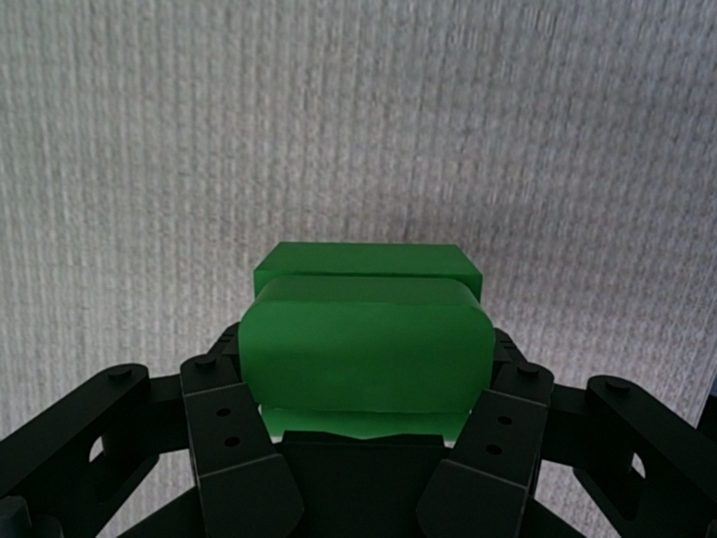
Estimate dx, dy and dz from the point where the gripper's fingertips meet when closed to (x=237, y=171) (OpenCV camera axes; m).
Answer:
(-0.065, -0.074, 0.075)

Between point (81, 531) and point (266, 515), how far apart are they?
0.177ft

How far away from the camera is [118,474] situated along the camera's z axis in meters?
0.099

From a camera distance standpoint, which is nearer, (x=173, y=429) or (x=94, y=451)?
(x=173, y=429)

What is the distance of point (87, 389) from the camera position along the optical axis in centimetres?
9.6

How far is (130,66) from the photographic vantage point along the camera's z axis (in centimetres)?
21.4

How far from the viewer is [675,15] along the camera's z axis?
0.664 ft

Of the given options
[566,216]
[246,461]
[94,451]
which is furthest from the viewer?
[94,451]

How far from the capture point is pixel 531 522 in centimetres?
6.5

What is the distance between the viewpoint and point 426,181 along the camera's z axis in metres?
0.225

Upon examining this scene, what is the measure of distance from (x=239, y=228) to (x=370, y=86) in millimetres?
98

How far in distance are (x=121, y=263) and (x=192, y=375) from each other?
0.168 m

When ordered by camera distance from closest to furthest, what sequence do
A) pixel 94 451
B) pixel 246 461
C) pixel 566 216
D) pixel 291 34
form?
pixel 246 461, pixel 291 34, pixel 566 216, pixel 94 451

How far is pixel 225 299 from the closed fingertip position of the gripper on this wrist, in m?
0.121

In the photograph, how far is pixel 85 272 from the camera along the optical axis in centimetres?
24.3

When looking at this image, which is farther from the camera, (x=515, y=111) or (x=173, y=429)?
(x=515, y=111)

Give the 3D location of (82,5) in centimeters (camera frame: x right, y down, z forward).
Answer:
(-13.0, -12.4, 20.7)

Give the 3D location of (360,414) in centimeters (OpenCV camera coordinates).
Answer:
(0.1, 4.4, 13.2)

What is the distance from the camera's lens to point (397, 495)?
0.070 m

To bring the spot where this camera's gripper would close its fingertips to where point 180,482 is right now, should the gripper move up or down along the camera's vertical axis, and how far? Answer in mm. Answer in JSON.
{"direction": "down", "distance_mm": 112}

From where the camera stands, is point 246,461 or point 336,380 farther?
point 336,380

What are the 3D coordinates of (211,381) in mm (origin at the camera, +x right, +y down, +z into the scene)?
(-33, 26, 100)

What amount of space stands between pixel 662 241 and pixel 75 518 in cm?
26.7

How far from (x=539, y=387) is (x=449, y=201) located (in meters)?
0.143

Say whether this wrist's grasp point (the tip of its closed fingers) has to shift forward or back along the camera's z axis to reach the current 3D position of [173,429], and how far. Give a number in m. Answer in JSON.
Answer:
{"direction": "back", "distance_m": 0.048}

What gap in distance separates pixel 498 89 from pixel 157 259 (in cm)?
19.7

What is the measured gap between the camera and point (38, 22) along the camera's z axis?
0.687 ft
